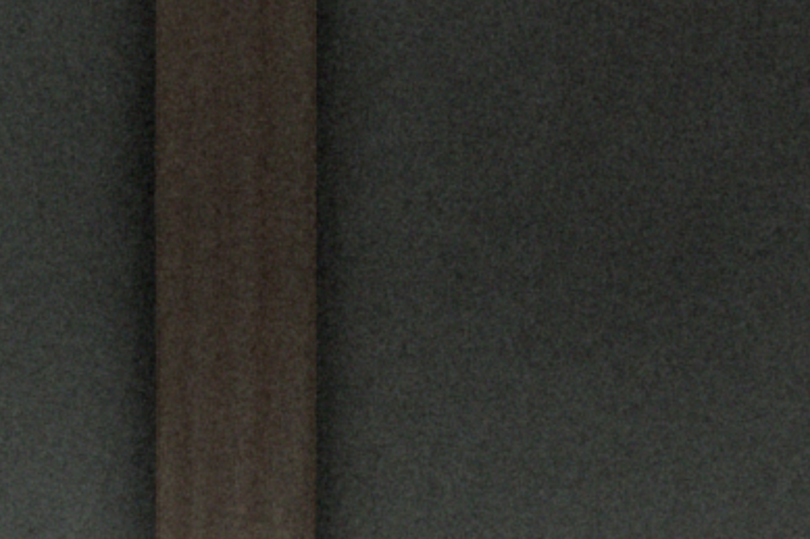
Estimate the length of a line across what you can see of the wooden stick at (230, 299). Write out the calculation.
Real size: about 1.7 cm
Opposite edges: (154, 299), (315, 299)
Size in the image = 315 - 154 = 161 px
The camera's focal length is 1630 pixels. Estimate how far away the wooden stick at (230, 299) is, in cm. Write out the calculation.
Depth = focal length * real size / size in the image = 1630 * 1.7 / 161 = 17.2 cm
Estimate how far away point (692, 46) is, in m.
0.177
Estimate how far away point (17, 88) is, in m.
0.177
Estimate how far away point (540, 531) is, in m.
0.177
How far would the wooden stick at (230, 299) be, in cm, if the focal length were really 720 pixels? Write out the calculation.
Depth = focal length * real size / size in the image = 720 * 1.7 / 161 = 7.6 cm
